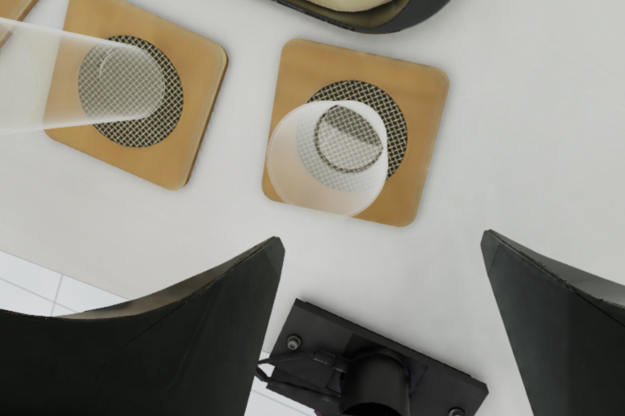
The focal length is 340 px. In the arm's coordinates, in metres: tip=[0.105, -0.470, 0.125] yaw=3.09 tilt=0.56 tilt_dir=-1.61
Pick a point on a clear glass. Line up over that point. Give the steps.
Clear glass: at (323, 153)
Spot straight below the gripper: (384, 158)
Error right in the image ~ -0.054 m
Error up in the image ~ 0.008 m
Image right, in the arm's axes = (cos(yaw), sin(yaw)) = (cos(3.09), sin(3.09)) = (-0.999, 0.052)
Image up, in the arm's axes = (-sin(yaw), cos(yaw)) = (-0.052, -0.999)
Move = error right * image right + error up * image up = -0.054 * (-0.999, 0.052) + 0.008 * (-0.052, -0.999) = (0.054, -0.011) m
New position = tip + move = (0.105, -0.470) + (0.054, -0.011) = (0.159, -0.481) m
Length of the move = sqrt(0.054**2 + (-0.011)**2) = 0.055 m
Lined up before the move (within 0.02 m)? 0.055 >= 0.02, so no
